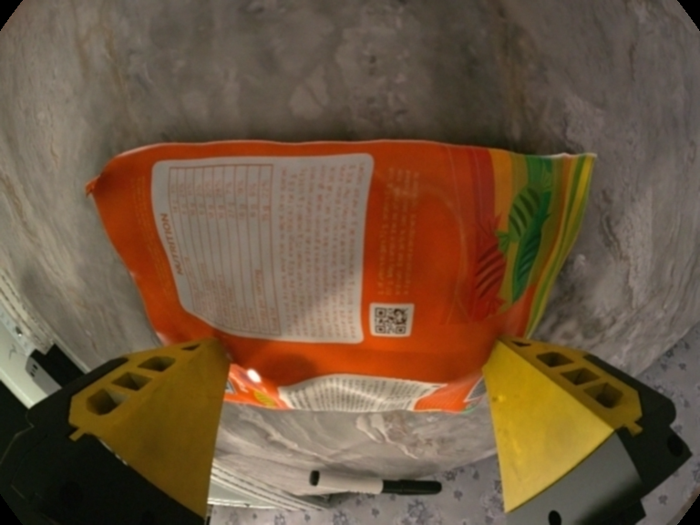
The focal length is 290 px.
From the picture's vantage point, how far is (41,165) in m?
0.077

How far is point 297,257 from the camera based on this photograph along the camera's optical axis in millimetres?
72

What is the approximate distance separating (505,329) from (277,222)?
8.2cm

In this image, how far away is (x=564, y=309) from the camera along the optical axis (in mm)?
120

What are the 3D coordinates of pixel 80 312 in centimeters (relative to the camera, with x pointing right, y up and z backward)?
(-16.8, -3.1, -12.3)

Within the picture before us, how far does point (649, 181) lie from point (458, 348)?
13.1cm

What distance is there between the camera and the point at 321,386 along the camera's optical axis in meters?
0.100

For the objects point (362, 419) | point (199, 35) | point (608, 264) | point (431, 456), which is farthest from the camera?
point (431, 456)

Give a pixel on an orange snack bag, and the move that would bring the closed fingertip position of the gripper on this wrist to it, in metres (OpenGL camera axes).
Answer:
(313,303), offset (-0.012, 0.020, 0.019)

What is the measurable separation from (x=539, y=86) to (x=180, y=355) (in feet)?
0.474

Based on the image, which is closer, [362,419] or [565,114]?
[565,114]

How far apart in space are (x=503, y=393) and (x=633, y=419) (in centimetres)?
4.8

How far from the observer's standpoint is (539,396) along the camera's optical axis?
6.0 centimetres

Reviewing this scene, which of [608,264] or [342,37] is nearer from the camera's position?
[342,37]

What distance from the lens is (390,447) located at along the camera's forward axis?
0.187 m

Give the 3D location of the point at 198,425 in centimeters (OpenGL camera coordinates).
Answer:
(-4.6, -4.9, -6.9)

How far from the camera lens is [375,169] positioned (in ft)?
0.211

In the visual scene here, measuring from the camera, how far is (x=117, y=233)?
2.88 inches
